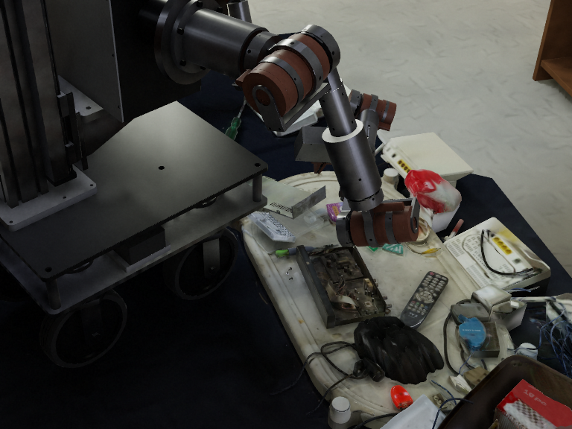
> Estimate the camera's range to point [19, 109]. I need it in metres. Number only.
1.52
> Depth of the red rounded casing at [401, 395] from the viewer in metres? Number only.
1.75
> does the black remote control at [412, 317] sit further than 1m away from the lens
Yes.
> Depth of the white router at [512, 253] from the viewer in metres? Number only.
2.06
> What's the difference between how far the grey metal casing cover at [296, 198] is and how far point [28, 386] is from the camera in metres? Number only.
0.41
